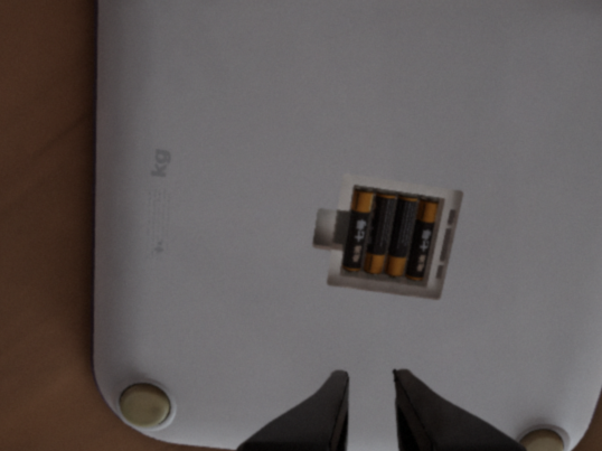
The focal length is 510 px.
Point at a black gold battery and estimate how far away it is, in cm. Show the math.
Position in the image: (413, 261)
Edge pixels: (413, 280), (429, 198)
Size in pixels = √((429 - 413)² + (280 - 198)²) = 84 px
Physical size ≈ 4.5 cm
Distance from the camera = focal length × physical size / size in pixels = 510 × 4.5 / 84 = 27.3 cm
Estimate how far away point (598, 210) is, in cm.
25.7
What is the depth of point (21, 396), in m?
0.30
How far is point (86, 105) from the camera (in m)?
0.25
